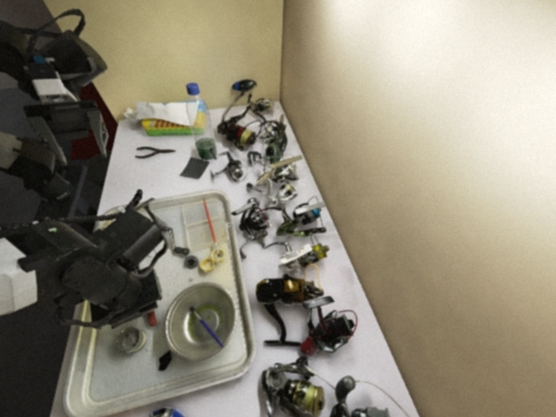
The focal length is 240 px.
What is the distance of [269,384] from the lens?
0.399 metres

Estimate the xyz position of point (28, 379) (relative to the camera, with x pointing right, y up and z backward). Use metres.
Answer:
(-1.068, -0.730, -0.997)

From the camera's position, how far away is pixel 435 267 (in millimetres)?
314

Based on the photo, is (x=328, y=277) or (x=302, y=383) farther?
(x=328, y=277)

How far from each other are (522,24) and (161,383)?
0.646 m

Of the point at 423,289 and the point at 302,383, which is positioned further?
the point at 302,383

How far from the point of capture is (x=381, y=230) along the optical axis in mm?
420

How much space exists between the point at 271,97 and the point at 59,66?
2.155ft

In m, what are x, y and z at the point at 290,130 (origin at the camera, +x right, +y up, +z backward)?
(0.043, 0.281, -0.846)

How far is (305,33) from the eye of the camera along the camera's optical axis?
58.6 cm

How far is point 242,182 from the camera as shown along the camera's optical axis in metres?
0.697

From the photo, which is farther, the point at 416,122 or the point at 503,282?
the point at 416,122

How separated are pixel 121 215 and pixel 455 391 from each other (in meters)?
0.521

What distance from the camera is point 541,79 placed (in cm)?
17.9

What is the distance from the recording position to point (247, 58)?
2.623ft

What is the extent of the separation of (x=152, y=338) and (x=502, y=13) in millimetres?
650

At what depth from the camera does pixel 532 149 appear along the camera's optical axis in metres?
0.193
